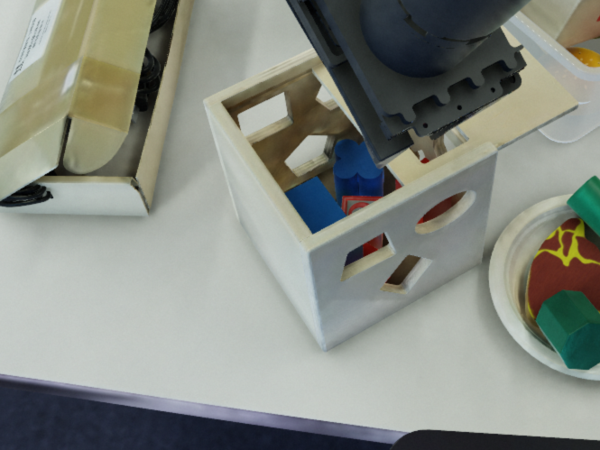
Q1. For my depth test, please say which of the cardboard box located at column 108, row 24 and the spot at column 51, row 447 is the farther object.
A1. The spot at column 51, row 447.

Q2. Need to know if the spot at column 472, row 218 is further from the camera than the spot at column 435, row 32. Reply YES or NO.
A2. YES.

Q3. In this picture, how far from the camera is the spot at column 21, row 181?
A3. 0.647 metres.

Q4. Let me know the depth of the spot at column 393, row 59.
A4. 0.411 metres.

Q5. The spot at column 396, row 71 or the spot at column 142, row 59, which one's closer?
A5. The spot at column 396, row 71.

